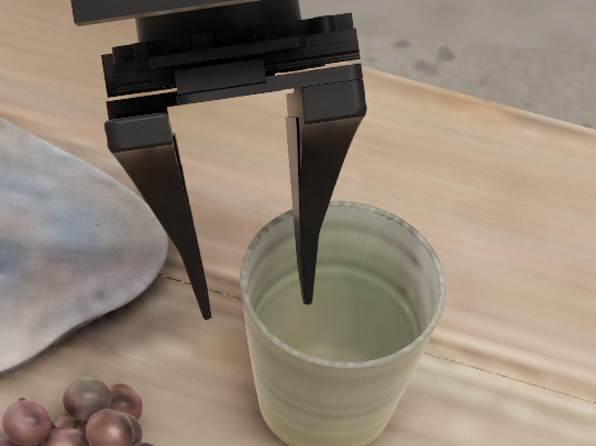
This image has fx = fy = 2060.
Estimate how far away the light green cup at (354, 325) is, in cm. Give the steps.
Real size ≈ 7.3 cm
Endpoints: (247, 341), (442, 312)
Size in pixels = √((442 - 247)² + (341 - 312)²) = 197 px
Distance = focal length · real size / size in pixels = 2060 · 7.3 / 197 = 76.3 cm
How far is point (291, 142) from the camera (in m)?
0.734
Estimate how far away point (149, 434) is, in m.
0.819
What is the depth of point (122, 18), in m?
0.625
